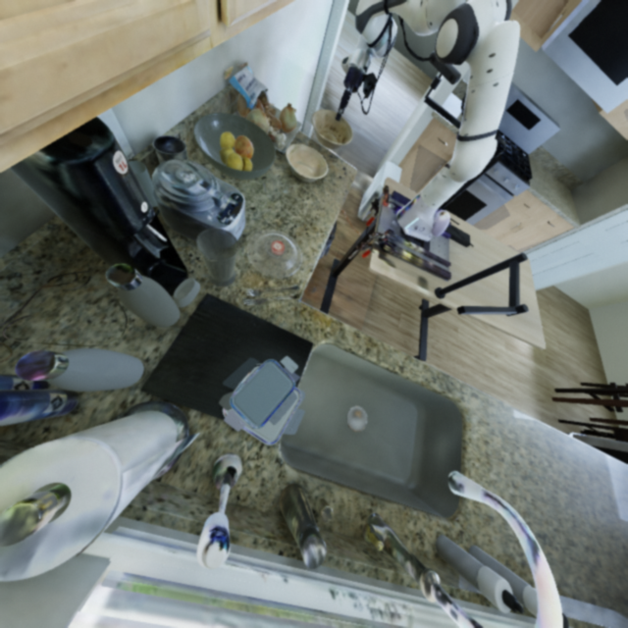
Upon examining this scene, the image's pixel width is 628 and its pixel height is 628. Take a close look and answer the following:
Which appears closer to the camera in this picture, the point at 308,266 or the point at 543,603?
the point at 543,603

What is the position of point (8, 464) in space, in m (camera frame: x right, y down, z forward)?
(-0.372, 0.183, 0.246)

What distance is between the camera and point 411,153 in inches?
81.39

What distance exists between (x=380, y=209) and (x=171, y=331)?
111.9 cm

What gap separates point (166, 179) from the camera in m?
0.57

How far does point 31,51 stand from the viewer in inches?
6.31

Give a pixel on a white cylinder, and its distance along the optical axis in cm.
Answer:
[39, 505], 22.1 cm

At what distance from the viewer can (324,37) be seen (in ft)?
5.19

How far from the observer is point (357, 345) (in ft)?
2.62

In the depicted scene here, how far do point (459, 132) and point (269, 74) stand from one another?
43.14 inches

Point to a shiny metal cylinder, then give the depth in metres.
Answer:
(299, 519), 0.459 metres

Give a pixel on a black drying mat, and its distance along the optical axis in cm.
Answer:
[227,342], 62.9 cm

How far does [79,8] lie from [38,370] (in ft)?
1.37

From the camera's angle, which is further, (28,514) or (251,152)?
(251,152)

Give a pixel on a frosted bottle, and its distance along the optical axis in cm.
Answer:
[48,366], 29.9 cm

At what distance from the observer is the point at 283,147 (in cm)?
94.6

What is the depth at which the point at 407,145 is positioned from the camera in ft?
6.64

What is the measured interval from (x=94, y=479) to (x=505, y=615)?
3.465 ft

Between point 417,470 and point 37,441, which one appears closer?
point 37,441

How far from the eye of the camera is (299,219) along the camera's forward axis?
0.90 metres

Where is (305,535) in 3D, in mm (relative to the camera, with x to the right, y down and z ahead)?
(-17, 458, 419)
